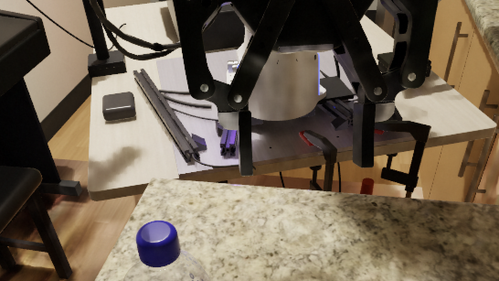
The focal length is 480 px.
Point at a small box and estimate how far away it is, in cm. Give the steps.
Pixel: (125, 105)
Opposite edges: (102, 108), (135, 104)
Size in pixels = sqrt((135 - 102)^2 + (108 - 104)^2) = 33 px
Actual size: about 6.2 cm
Depth = focal length * actual size / size in pixels = 480 * 6.2 / 33 = 90.2 cm
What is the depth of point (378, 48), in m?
1.12
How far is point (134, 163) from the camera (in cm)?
81.9
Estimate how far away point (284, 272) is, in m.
0.54
